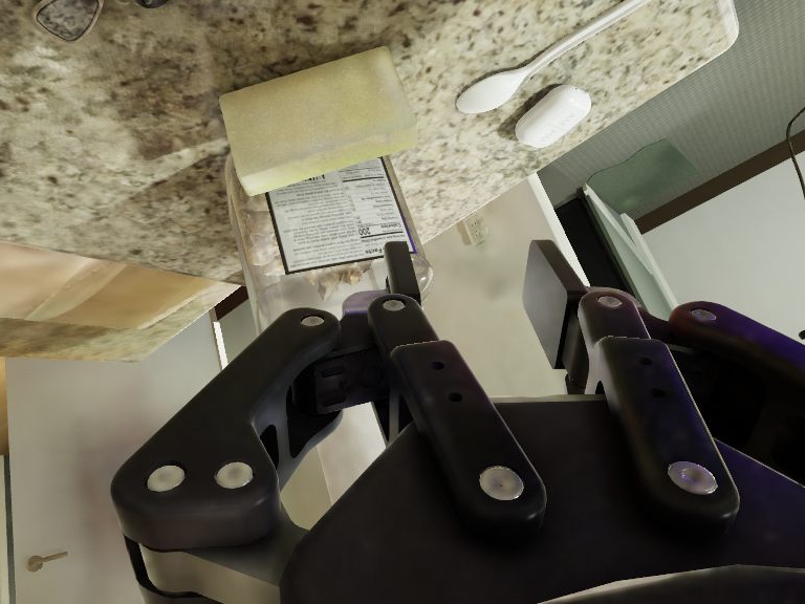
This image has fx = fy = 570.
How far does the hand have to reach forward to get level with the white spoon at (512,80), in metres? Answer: 0.291 metres
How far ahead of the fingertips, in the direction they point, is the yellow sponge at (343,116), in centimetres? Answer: 20.8 centimetres
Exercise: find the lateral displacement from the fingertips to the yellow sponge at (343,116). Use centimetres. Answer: 4.0 centimetres left
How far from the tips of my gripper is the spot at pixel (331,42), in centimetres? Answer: 24.4 centimetres
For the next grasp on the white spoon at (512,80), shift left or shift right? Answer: Right
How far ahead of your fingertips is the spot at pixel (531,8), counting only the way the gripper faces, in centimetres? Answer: 26.7 centimetres
